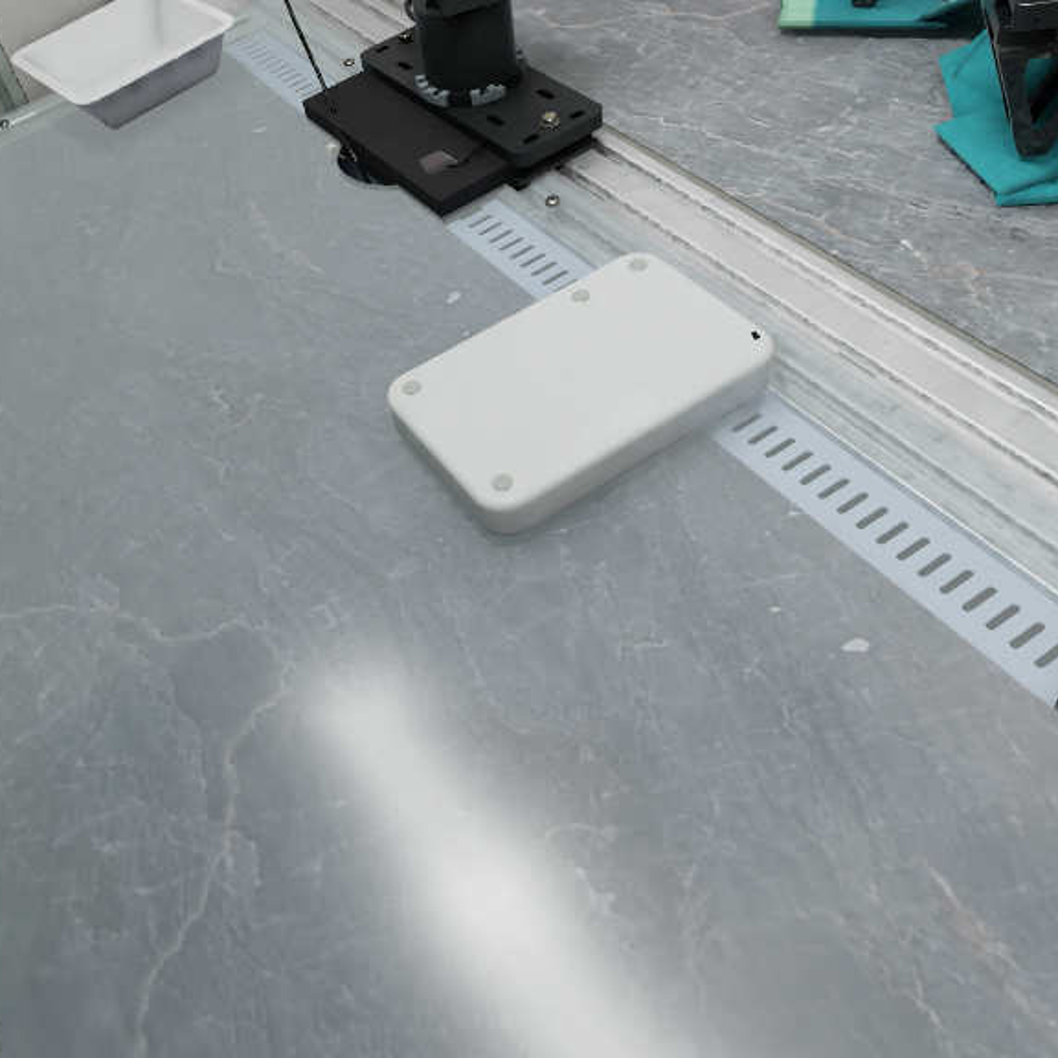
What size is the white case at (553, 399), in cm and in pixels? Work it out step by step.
True size: about 16.8 cm
Edge pixels: (432, 471), (722, 301)
Size in the image = sqrt((722 - 432)^2 + (471 - 301)^2) = 336 px
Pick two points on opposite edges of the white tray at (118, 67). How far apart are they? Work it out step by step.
True size: about 14.1 cm
Edge pixels: (59, 93), (220, 11)
Size in the image = sqrt((220 - 59)^2 + (93 - 11)^2) = 181 px
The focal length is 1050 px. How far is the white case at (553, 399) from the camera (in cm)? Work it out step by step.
Distance from the camera = focal length * true size / size in the image = 1050 * 16.8 / 336 = 52.5 cm
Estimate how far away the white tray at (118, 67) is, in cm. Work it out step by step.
Distance from the camera = focal length * true size / size in the image = 1050 * 14.1 / 181 = 81.8 cm
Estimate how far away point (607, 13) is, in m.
0.778
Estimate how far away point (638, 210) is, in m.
0.623
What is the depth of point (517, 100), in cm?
67.9
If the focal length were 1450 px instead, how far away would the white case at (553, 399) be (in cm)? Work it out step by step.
Distance from the camera = focal length * true size / size in the image = 1450 * 16.8 / 336 = 72.5 cm
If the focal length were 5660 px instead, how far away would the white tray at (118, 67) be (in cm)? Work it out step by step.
Distance from the camera = focal length * true size / size in the image = 5660 * 14.1 / 181 = 440.9 cm
